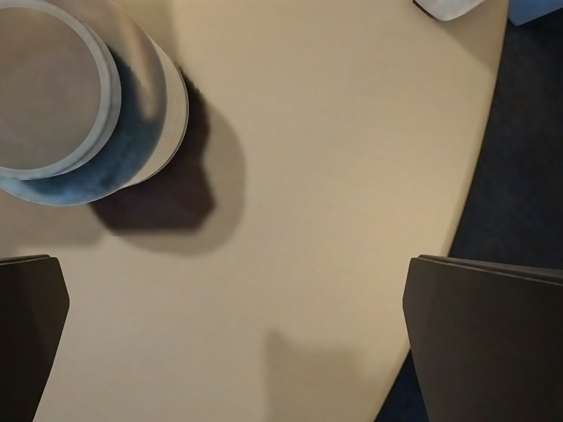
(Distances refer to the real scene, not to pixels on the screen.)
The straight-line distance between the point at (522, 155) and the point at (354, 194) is one thousand one hundred seventy-eight millimetres.
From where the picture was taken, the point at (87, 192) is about one hundred seventy-one millimetres away.
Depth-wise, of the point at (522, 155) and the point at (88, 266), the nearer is the point at (88, 266).
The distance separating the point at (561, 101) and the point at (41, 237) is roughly one thousand two hundred seventy-five millimetres.
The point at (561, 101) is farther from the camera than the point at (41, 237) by one thousand eighty-five millimetres.
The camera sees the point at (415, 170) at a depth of two hundred forty-seven millimetres.
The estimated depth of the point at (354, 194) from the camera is two hundred forty-seven millimetres.
